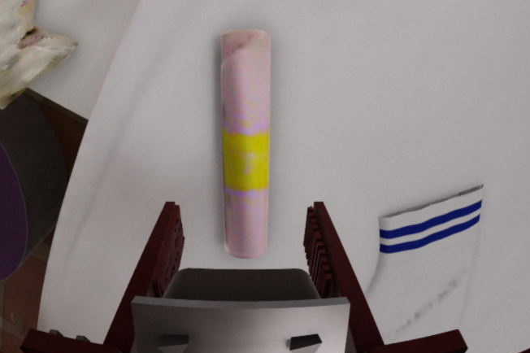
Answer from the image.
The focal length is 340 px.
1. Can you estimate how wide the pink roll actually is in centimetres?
3.1 centimeters
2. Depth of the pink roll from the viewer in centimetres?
22.1 centimeters
